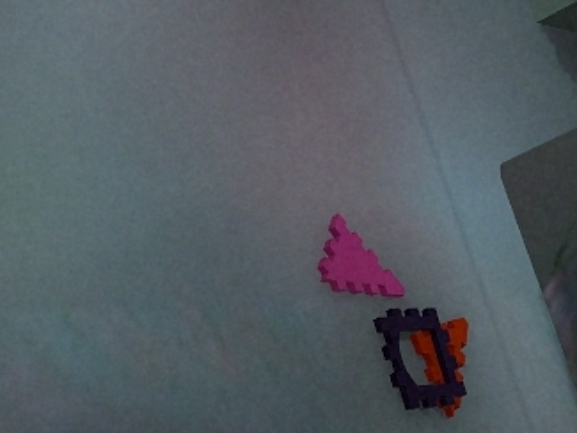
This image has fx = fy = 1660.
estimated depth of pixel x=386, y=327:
800 mm
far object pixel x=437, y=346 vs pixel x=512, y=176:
pixel x=512, y=176
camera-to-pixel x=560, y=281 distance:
955 mm
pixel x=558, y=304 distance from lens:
955 mm
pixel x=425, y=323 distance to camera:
823 mm
